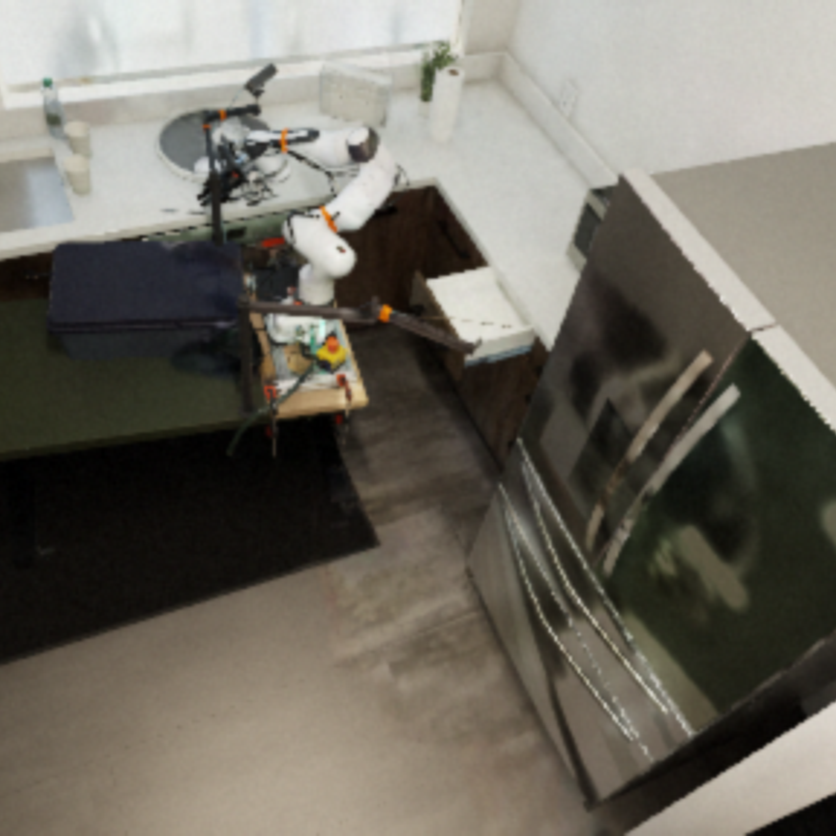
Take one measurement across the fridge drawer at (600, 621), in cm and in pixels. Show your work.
True size ≈ 89.4 cm
Edges: (504, 470), (679, 745)
Size in pixels = √((679 - 504)² + (745 - 470)²) = 326 px
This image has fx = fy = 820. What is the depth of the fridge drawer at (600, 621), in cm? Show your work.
Depth = focal length × true size / size in pixels = 820 × 89.4 / 326 = 224.9 cm
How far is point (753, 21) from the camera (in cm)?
237.7
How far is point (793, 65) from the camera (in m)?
2.292
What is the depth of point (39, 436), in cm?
236.7
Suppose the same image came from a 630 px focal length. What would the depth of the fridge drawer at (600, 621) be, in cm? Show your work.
Depth = focal length × true size / size in pixels = 630 × 89.4 / 326 = 172.8 cm
